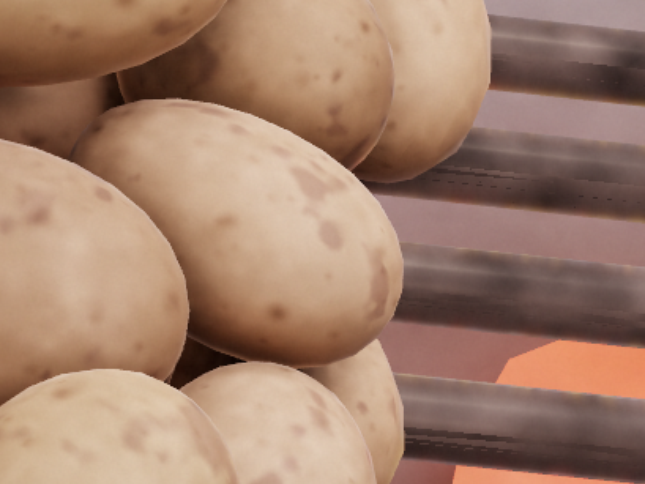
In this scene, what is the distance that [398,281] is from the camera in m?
0.39

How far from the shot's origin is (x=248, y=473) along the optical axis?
0.36 metres

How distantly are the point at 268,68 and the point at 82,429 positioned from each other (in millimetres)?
107

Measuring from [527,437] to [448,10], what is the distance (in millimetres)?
92

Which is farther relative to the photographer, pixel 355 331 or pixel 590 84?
pixel 590 84

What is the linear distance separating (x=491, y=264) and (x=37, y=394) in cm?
15.3

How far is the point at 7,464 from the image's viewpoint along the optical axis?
12.59 inches

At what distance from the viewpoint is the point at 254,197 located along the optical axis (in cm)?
37.5

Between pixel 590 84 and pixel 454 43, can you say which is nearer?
pixel 454 43

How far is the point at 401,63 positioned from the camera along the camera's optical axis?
1.463ft

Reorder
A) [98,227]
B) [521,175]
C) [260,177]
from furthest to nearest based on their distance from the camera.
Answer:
1. [521,175]
2. [260,177]
3. [98,227]

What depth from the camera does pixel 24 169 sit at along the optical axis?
35.2cm

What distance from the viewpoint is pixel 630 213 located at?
48.1 centimetres

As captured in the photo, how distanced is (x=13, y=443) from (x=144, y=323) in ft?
0.12

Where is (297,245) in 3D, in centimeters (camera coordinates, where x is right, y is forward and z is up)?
(-0.4, 37.4, -0.1)

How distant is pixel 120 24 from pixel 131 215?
1.37 inches

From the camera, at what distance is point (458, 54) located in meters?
0.45

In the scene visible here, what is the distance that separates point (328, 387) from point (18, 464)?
96mm

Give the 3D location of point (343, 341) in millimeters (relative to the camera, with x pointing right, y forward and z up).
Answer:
(4, 383, -18)

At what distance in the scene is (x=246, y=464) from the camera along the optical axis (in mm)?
357

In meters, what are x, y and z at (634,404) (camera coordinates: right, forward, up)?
(0.065, 0.447, -0.034)

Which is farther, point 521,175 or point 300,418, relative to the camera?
point 521,175

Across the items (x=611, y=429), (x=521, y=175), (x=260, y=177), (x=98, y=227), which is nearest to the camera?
(x=98, y=227)
